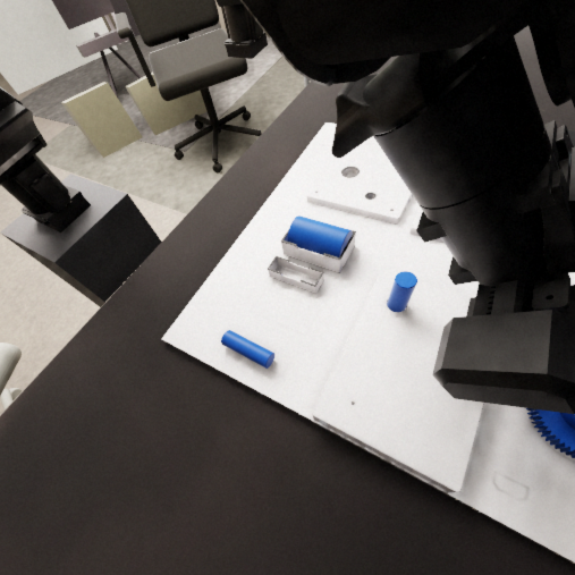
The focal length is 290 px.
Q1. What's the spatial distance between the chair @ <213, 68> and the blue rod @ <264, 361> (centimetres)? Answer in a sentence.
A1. It's about 183.0 cm.

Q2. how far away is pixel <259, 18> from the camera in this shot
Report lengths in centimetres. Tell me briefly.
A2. Looks like 12.3 cm.

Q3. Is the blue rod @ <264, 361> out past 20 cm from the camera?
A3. Yep

